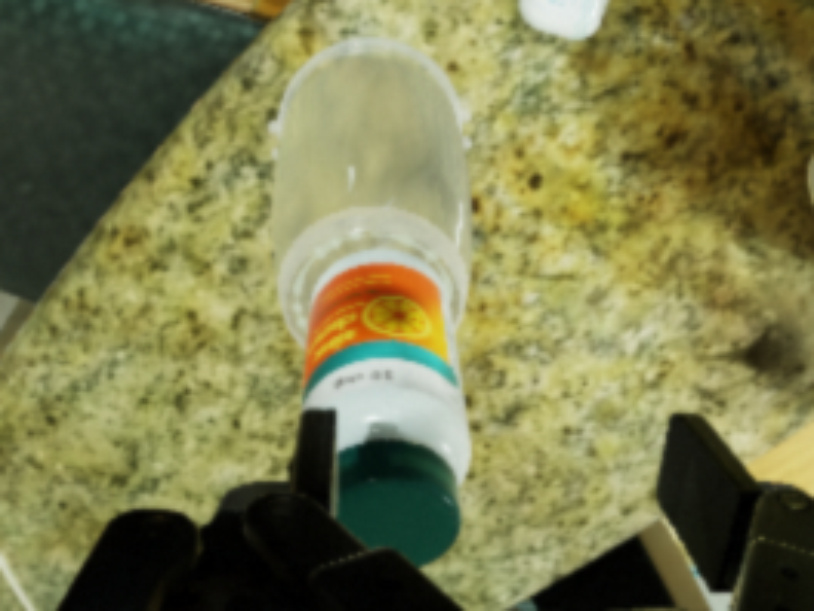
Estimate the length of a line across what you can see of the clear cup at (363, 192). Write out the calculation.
Actual size ≈ 8.2 cm
Edge pixels: (272, 192), (470, 192)
Size in the image = 470 − 272 = 198 px
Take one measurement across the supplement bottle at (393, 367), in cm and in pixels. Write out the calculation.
Actual size ≈ 4.6 cm
Edge pixels: (305, 367), (458, 367)
Size in the image = 458 − 305 = 153 px
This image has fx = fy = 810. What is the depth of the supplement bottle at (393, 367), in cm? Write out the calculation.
Depth = focal length × actual size ÷ size in the image = 810 × 4.6 ÷ 153 = 24.4 cm
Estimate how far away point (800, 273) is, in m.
0.504
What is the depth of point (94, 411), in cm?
56.9
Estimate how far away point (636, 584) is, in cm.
72.2
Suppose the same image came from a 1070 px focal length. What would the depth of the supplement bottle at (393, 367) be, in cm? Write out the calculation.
Depth = focal length × actual size ÷ size in the image = 1070 × 4.6 ÷ 153 = 32.2 cm
